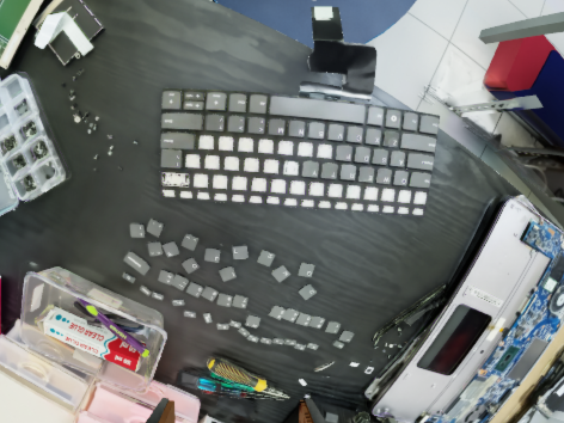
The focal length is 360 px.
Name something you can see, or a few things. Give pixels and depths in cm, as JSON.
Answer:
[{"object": "green touchpad module", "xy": [14, 8], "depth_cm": 26.8}, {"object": "blue screwdriver", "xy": [227, 388], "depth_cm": 41.4}]

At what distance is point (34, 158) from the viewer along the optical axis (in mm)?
317

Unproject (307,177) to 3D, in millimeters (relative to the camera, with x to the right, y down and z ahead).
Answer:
(25, -33, 352)

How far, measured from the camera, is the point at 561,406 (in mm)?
453

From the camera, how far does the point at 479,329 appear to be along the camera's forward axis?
1.360 feet

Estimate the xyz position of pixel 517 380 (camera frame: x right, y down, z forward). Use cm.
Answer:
(36.6, 25.3, 43.3)

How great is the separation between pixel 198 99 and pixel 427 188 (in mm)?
248

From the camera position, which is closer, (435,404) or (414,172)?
(414,172)

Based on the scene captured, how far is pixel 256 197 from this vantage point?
353mm

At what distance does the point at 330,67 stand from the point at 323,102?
0.034 metres

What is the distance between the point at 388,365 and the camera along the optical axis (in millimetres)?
427

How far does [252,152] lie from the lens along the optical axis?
341 millimetres

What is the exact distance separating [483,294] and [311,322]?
0.215 metres

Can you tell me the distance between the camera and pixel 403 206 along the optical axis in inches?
14.51

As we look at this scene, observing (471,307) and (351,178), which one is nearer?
(351,178)

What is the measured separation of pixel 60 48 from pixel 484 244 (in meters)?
0.500

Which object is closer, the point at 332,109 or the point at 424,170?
the point at 332,109

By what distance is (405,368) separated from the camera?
41.1 centimetres
